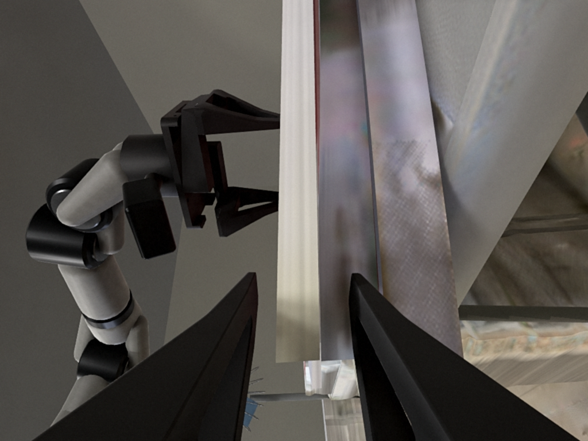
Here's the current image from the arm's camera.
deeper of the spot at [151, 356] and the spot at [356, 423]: the spot at [356, 423]
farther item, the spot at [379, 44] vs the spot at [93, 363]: the spot at [93, 363]
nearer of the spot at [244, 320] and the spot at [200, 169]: the spot at [244, 320]
